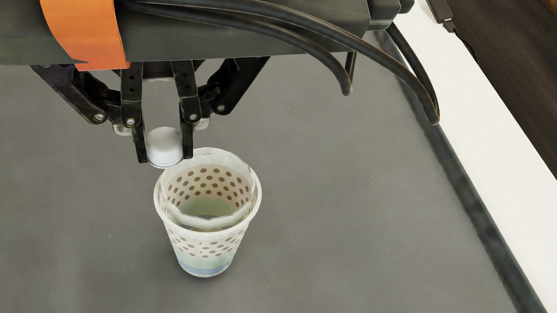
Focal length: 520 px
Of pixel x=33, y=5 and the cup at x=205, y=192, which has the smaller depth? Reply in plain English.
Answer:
Pretty sure it's pixel x=33, y=5.
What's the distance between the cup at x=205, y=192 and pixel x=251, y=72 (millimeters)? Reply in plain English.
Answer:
Somewhere around 207 mm.
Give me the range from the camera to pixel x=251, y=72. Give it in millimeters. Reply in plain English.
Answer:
It's roughly 319 mm from the lens.
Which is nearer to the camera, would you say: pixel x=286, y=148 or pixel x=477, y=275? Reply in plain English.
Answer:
pixel x=477, y=275
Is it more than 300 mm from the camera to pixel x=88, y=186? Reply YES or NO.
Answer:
YES.
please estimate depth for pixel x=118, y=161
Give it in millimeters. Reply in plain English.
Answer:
Maybe 590 mm.
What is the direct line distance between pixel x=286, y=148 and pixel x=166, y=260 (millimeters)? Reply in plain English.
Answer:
roughly 203 mm
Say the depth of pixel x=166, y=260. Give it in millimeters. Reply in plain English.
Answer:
515 mm.
